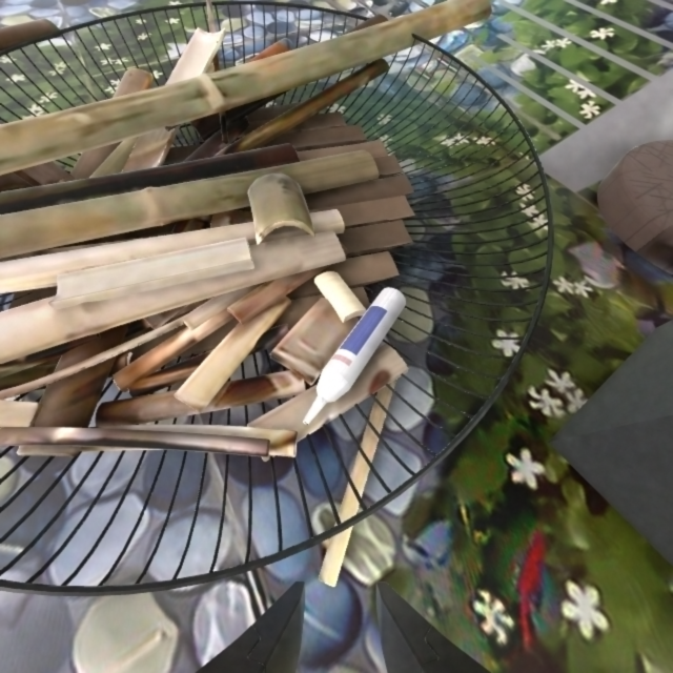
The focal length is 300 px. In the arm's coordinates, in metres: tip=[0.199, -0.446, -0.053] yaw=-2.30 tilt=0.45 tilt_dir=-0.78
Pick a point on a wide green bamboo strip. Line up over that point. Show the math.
Wide green bamboo strip: pixel (103, 223)
Going straight down, the gripper lands at: (338, 570)
Error right in the picture ≈ -0.153 m
Error up in the picture ≈ 0.193 m
Picture right, in the arm's axes = (cos(yaw), sin(yaw)) = (cos(-2.30), sin(-2.30)) = (-0.666, -0.746)
Picture up, in the arm's axes = (-sin(yaw), cos(yaw)) = (0.746, -0.666)
Move = error right × picture right + error up × picture up = -0.153 × (-0.666, -0.746) + 0.193 × (0.746, -0.666) = (0.246, -0.014) m
New position = tip + move = (0.199, -0.446) + (0.246, -0.014) = (0.445, -0.460) m
Length of the move = √(0.246² + (-0.014)²) = 0.246 m
Lined up before moving (within 0.02 m)? 0.246 ≥ 0.02, so no
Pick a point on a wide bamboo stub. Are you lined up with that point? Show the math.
Wide bamboo stub: pixel (277, 191)
Going straight down, the gripper lands at: (338, 570)
Error right in the picture ≈ -0.041 m
Error up in the picture ≈ 0.214 m
Picture right, in the arm's axes = (cos(yaw), sin(yaw)) = (cos(-2.30), sin(-2.30)) = (-0.666, -0.746)
Picture up, in the arm's axes = (-sin(yaw), cos(yaw)) = (0.746, -0.666)
Move = error right × picture right + error up × picture up = -0.041 × (-0.666, -0.746) + 0.214 × (0.746, -0.666) = (0.187, -0.112) m
New position = tip + move = (0.199, -0.446) + (0.187, -0.112) = (0.386, -0.558) m
Length of the move = √(0.187² + (-0.112)²) = 0.218 m
Lined up (within 0.02 m)? 0.218 ≥ 0.02, so no
